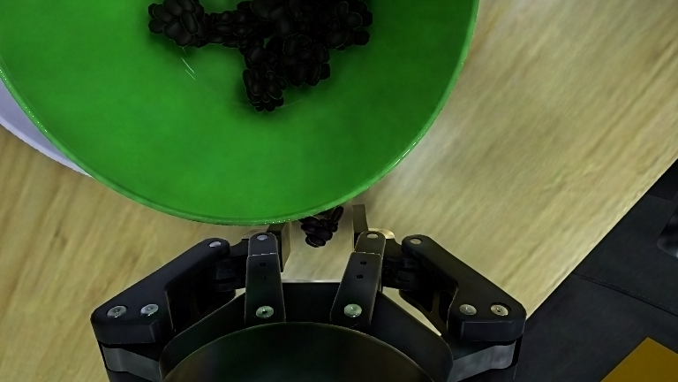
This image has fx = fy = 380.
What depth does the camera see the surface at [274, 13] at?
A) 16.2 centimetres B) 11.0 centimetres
A) 16.2 centimetres

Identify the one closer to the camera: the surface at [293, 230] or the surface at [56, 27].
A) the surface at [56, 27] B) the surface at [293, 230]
A) the surface at [56, 27]

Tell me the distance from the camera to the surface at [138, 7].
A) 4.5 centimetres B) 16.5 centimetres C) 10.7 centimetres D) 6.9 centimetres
B) 16.5 centimetres

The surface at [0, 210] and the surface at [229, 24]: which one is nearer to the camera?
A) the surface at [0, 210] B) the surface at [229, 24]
B) the surface at [229, 24]

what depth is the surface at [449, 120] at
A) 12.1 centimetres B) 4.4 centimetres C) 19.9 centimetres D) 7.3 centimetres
C) 19.9 centimetres

